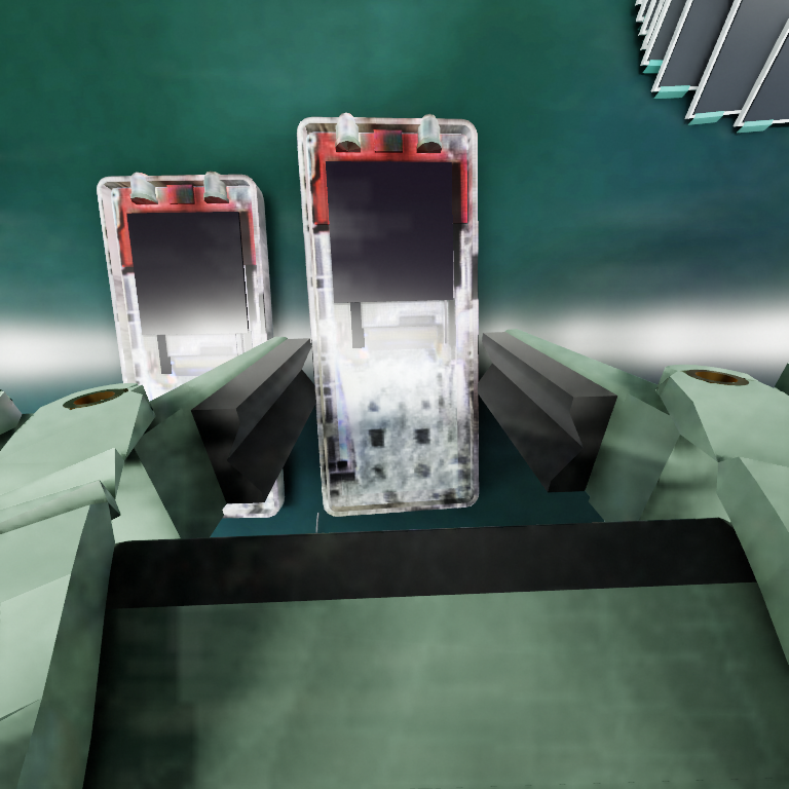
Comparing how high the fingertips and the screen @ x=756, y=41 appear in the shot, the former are lower.
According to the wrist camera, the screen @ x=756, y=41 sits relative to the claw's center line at 10.0 centimeters up.
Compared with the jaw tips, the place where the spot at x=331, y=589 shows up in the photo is lower.
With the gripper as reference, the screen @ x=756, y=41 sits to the right.
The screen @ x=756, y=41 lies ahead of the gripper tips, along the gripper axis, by 3.6 centimeters.
